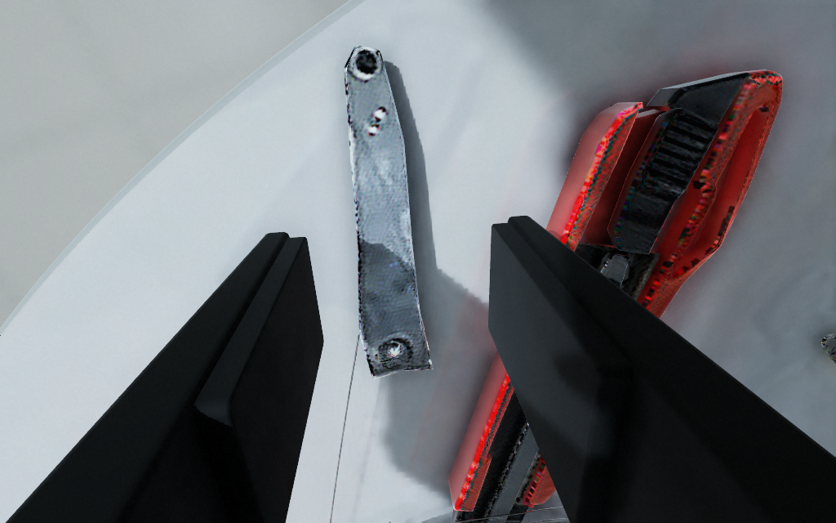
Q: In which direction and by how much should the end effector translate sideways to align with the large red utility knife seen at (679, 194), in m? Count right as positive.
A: +0.064
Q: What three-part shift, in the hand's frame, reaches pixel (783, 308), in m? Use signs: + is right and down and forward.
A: [+0.118, +0.030, +0.032]
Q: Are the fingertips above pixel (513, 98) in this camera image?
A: no
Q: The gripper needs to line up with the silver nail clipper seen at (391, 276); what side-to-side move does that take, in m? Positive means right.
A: -0.002
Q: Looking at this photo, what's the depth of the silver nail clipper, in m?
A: 0.098
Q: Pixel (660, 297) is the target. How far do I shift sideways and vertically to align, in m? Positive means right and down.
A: [+0.067, +0.016]
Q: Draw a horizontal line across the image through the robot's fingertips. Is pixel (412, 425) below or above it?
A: below
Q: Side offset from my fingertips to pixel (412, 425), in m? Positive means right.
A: +0.003
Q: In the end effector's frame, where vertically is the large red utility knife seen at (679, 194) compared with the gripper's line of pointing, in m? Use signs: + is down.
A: -0.011
